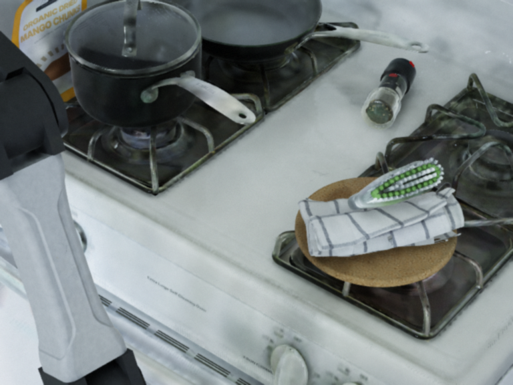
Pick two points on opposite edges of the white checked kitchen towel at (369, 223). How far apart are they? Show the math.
True size ~ 17.4 cm
Endpoints: (306, 228), (463, 217)
Size in the image = sqrt((463 - 306)**2 + (228 - 217)**2) = 157 px
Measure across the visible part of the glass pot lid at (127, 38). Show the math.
True size ~ 16.7 cm
Endpoints: (64, 38), (200, 38)
Size in the image = 200 - 64 = 136 px
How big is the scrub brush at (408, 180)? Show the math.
True size ~ 11.2 cm
Endpoints: (348, 205), (442, 168)
Size in the image = sqrt((442 - 348)**2 + (205 - 168)**2) = 101 px
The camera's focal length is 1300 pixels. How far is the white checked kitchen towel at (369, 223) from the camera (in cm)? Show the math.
Depth = focal length * true size / size in the image = 1300 * 17.4 / 157 = 144.1 cm
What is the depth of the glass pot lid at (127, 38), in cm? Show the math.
Depth = focal length * true size / size in the image = 1300 * 16.7 / 136 = 159.6 cm
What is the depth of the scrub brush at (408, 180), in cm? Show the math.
Depth = focal length * true size / size in the image = 1300 * 11.2 / 101 = 144.2 cm
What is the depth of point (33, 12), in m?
1.59
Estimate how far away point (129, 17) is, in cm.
156.5
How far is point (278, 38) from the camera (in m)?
1.76
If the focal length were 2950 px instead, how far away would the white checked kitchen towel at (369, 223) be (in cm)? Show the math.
Depth = focal length * true size / size in the image = 2950 * 17.4 / 157 = 326.9 cm
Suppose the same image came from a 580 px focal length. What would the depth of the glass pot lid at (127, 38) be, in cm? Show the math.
Depth = focal length * true size / size in the image = 580 * 16.7 / 136 = 71.2 cm
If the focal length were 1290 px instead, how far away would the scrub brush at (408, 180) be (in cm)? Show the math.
Depth = focal length * true size / size in the image = 1290 * 11.2 / 101 = 143.0 cm
